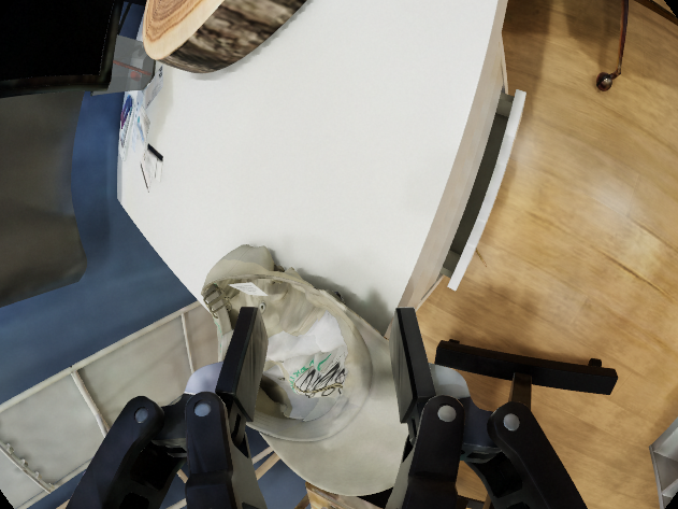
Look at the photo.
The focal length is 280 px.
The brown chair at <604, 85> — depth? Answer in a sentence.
The camera is 44.0 centimeters from the brown chair at <604, 85>.

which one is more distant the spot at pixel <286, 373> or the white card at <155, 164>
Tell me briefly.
the white card at <155, 164>

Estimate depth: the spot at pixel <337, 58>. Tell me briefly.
Close to 17.3 centimeters.

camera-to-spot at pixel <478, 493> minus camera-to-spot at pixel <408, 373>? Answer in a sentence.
The spot at pixel <478, 493> sits 89.6 centimeters further back.

